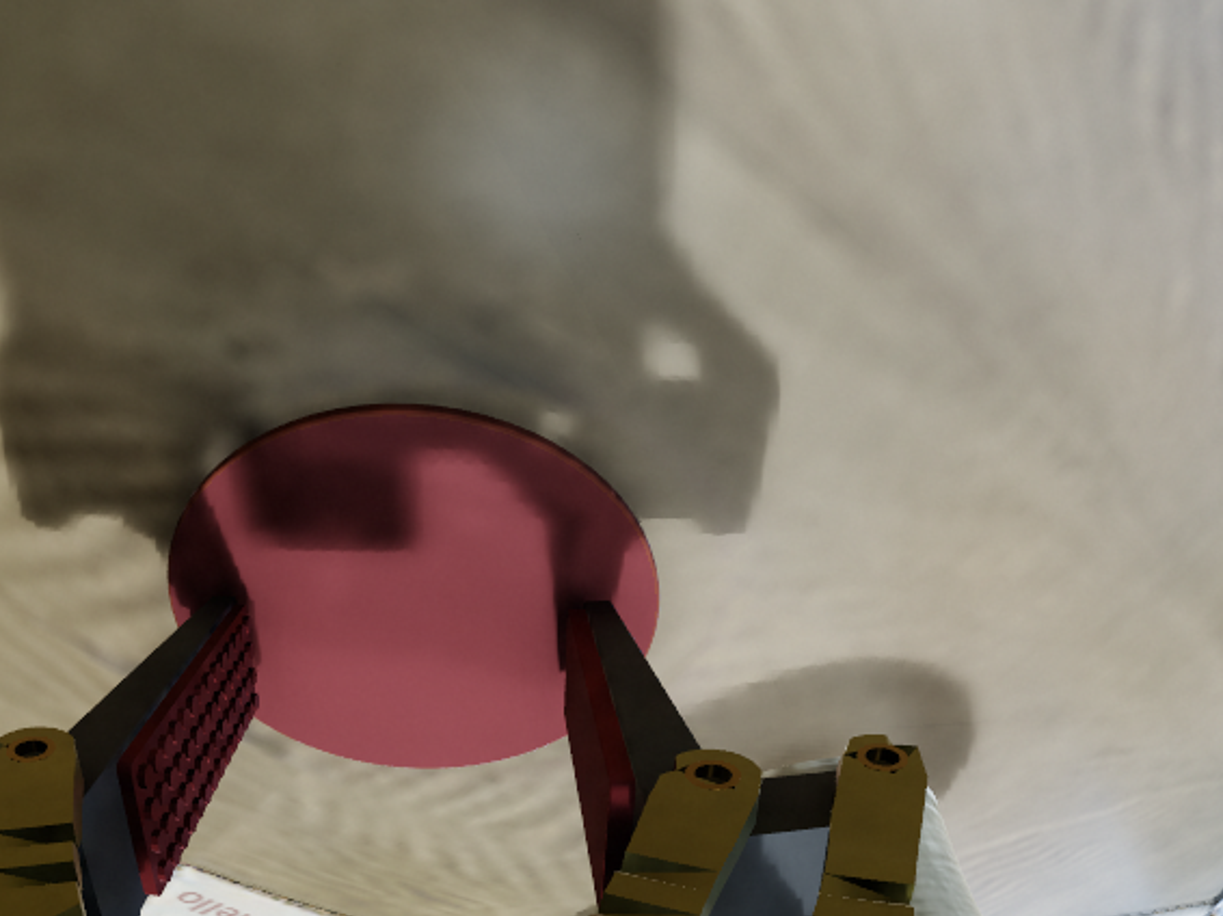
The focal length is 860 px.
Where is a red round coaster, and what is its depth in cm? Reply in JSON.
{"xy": [444, 597], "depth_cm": 14.6}
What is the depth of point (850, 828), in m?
0.07
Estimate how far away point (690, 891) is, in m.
0.06
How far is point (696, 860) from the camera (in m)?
0.07
